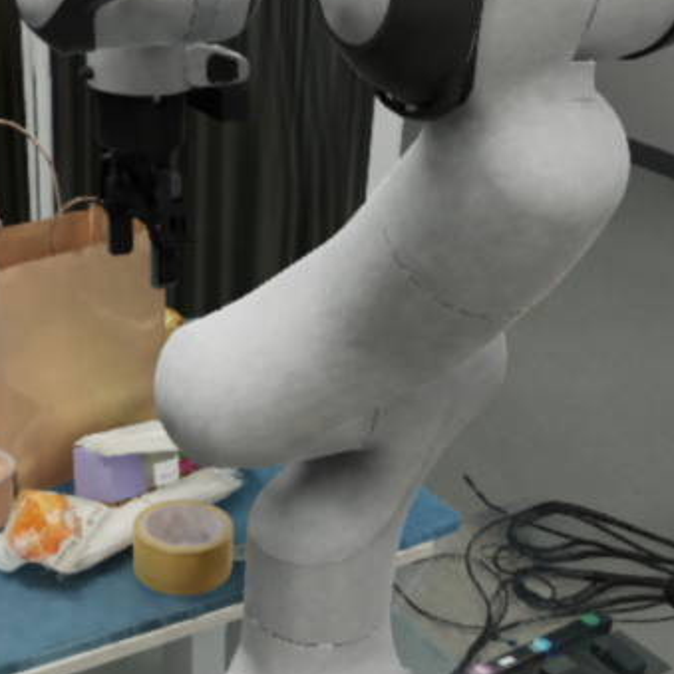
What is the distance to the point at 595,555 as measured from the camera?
2.67 meters

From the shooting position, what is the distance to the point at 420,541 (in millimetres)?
1384

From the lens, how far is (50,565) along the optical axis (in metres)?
1.21

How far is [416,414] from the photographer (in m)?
0.88

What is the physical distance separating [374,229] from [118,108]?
1.366ft

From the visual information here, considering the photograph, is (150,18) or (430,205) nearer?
(430,205)

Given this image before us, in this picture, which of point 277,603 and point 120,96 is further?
point 120,96

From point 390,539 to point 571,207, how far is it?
347 millimetres

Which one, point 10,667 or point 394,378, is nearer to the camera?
point 394,378

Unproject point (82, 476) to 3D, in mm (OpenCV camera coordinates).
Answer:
(-261, 142, 1333)

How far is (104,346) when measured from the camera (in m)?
1.40

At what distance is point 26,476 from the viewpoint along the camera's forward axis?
1.38 meters

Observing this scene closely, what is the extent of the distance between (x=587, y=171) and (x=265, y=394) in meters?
0.25

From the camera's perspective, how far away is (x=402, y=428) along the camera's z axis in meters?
0.89

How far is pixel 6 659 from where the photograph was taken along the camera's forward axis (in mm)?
1135

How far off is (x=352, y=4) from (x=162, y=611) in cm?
74.8

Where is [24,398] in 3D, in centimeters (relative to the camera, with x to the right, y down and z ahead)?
(-32.0, 6.3, 133.4)
